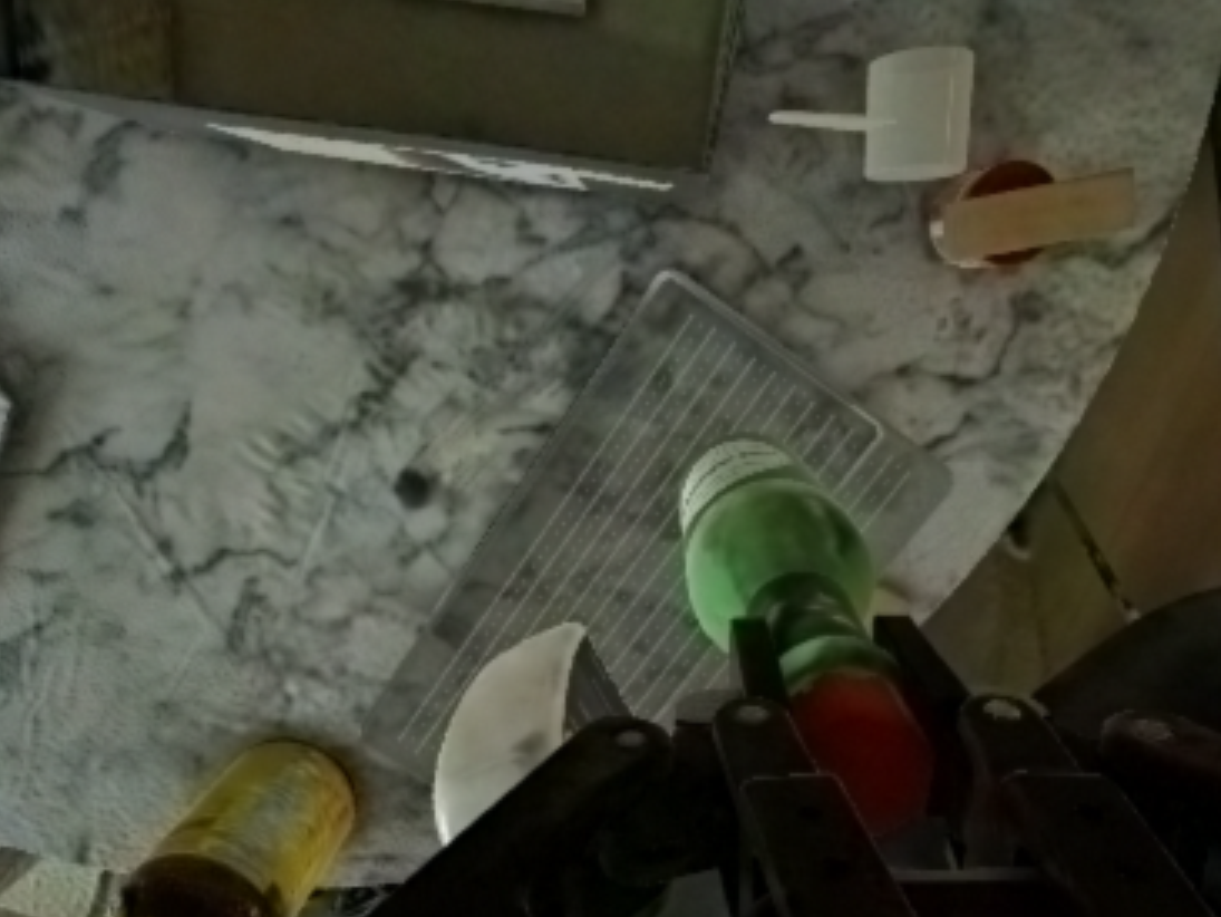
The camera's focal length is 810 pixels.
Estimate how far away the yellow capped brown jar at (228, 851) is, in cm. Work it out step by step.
Actual size ≈ 7.9 cm
Edges: (177, 820), (307, 900)
Size in the image = √((307 - 177)² + (900 - 820)²) = 153 px
Distance = focal length · actual size / size in the image = 810 · 7.9 / 153 = 41.8 cm
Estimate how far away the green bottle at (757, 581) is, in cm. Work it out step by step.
Actual size ≈ 4.5 cm
Edges: (692, 599), (869, 552)
Size in the image = √((869 - 692)² + (599 - 552)²) = 183 px
Distance = focal length · actual size / size in the image = 810 · 4.5 / 183 = 19.9 cm
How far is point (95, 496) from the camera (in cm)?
46.7
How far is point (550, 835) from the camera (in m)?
0.095
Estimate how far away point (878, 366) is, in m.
0.433
